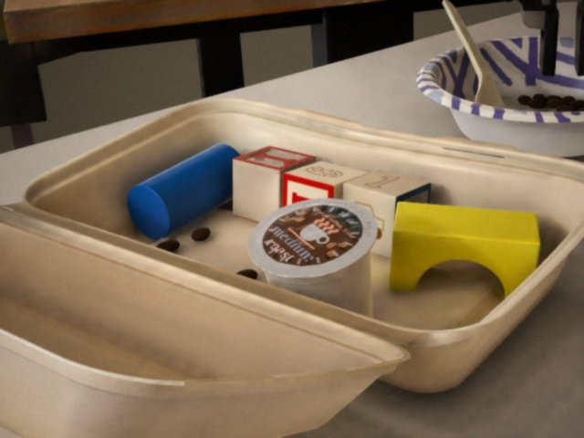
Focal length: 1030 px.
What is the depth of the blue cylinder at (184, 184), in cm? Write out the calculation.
Real size ≈ 2.9 cm
Endpoints: (174, 165), (201, 217)
Size in pixels = sqrt((201 - 174)^2 + (217 - 165)^2) = 59 px
Distance from the camera = focal length * real size / size in pixels = 1030 * 2.9 / 59 = 50.6 cm
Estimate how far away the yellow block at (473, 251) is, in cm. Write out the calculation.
Real size ≈ 6.0 cm
Endpoints: (391, 245), (538, 257)
Size in pixels = sqrt((538 - 391)^2 + (257 - 245)^2) = 147 px
Distance from the camera = focal length * real size / size in pixels = 1030 * 6.0 / 147 = 42.0 cm
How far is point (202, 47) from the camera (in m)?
2.001
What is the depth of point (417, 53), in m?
0.767
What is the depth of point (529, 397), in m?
0.384
